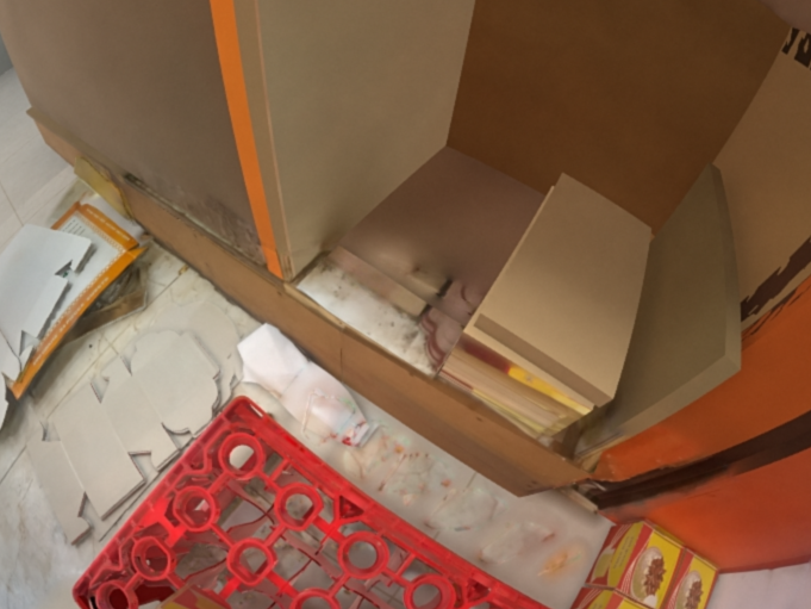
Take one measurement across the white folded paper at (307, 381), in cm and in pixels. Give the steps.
Real size ~ 8.0 cm
Edges: (285, 408), (320, 367)
Apparent size = sqrt((320 - 285)**2 + (408 - 367)**2) = 54 px
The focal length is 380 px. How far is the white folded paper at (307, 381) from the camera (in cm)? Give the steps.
Distance = focal length * real size / apparent size = 380 * 8.0 / 54 = 56.3 cm
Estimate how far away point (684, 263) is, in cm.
29.4
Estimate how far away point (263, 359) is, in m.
0.569
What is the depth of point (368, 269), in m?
0.463
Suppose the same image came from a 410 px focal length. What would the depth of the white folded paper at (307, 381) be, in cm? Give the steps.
Distance = focal length * real size / apparent size = 410 * 8.0 / 54 = 60.7 cm
